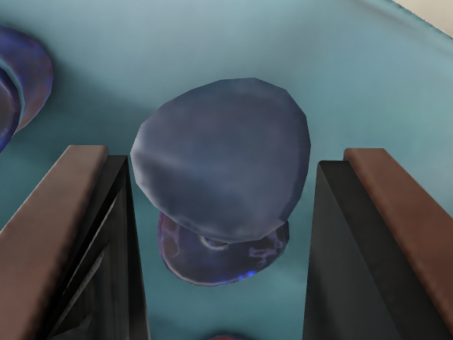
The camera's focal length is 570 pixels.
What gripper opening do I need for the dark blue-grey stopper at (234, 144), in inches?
about 0.8 inches
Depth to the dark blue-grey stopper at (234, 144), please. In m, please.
about 0.061 meters
